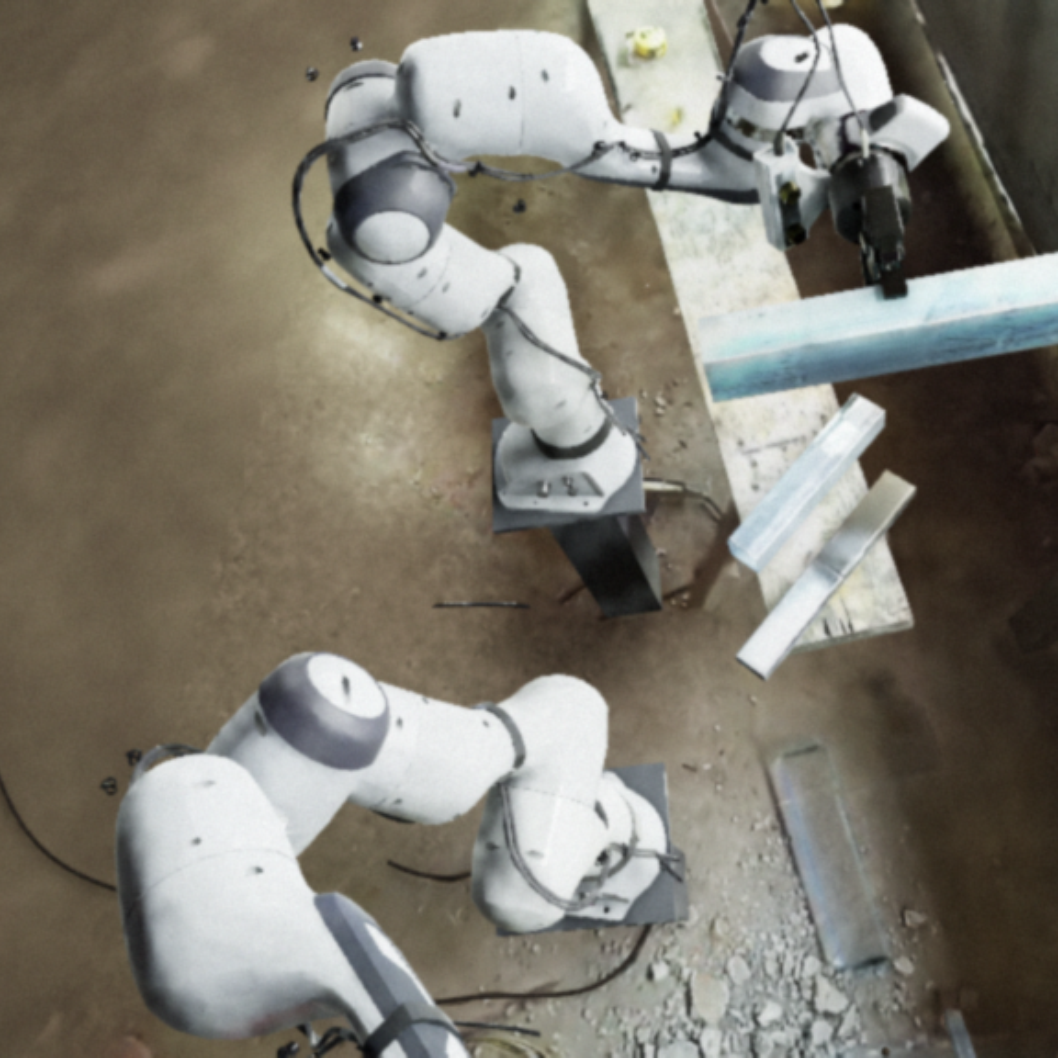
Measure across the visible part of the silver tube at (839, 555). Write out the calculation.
Physical size ~ 34.8 cm
Edge pixels: (749, 669), (901, 479)
Size in pixels = sqrt((901 - 749)**2 + (669 - 479)**2) = 243 px
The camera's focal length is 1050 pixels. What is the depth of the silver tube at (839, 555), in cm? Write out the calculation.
Depth = focal length * physical size / size in pixels = 1050 * 34.8 / 243 = 150.4 cm
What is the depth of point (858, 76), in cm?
104.4
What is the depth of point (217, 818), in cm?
67.3
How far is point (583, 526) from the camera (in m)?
1.71
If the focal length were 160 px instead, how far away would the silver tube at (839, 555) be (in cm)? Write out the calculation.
Depth = focal length * physical size / size in pixels = 160 * 34.8 / 243 = 22.9 cm
